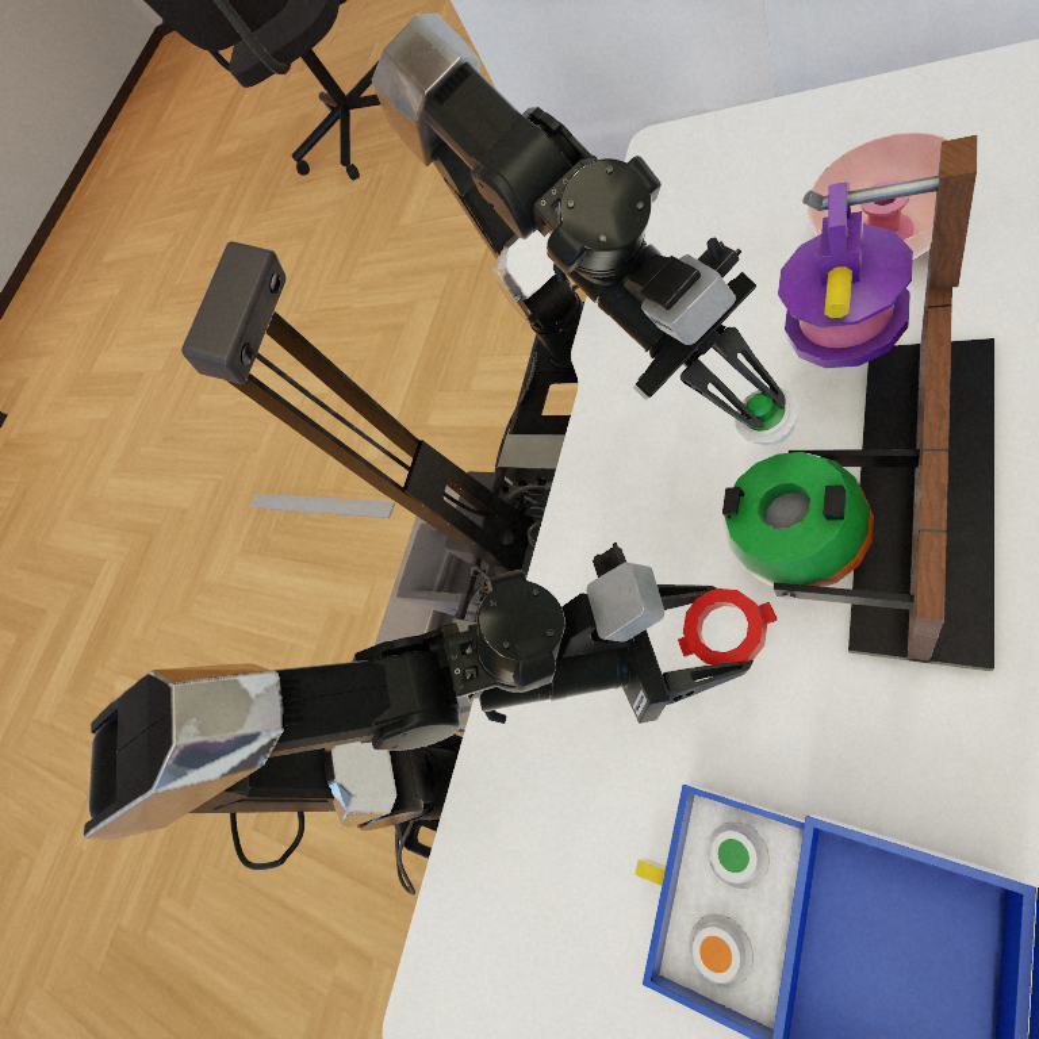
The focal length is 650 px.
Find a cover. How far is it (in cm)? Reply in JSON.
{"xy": [870, 261], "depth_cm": 52.7}
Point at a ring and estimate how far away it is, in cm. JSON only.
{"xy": [735, 597], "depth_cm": 52.2}
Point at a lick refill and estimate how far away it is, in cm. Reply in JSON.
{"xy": [713, 959], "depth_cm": 49.2}
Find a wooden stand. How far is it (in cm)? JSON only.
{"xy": [800, 547], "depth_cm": 51.2}
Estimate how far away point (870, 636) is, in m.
0.571
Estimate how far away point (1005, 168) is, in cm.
69.0
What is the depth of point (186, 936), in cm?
165.3
